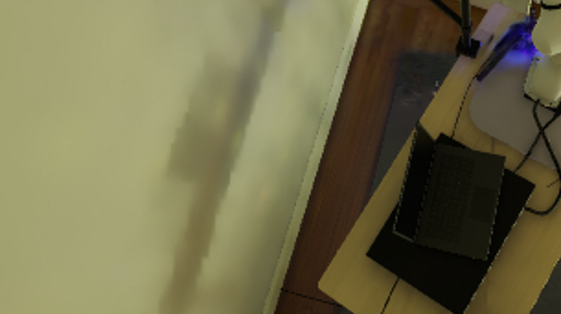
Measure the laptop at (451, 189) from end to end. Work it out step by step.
Real size ≈ 33.5 cm
Opposite edges: (438, 249), (461, 149)
Size in pixels = √((461 − 438)² + (249 − 149)²) = 103 px
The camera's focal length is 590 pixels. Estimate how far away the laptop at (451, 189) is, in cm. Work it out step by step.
Distance = focal length × real size ÷ size in pixels = 590 × 33.5 ÷ 103 = 191.9 cm
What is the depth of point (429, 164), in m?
1.914
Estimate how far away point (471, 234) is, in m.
1.853
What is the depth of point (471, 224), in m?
1.862
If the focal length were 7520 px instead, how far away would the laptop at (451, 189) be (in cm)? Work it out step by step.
Distance = focal length × real size ÷ size in pixels = 7520 × 33.5 ÷ 103 = 2445.8 cm
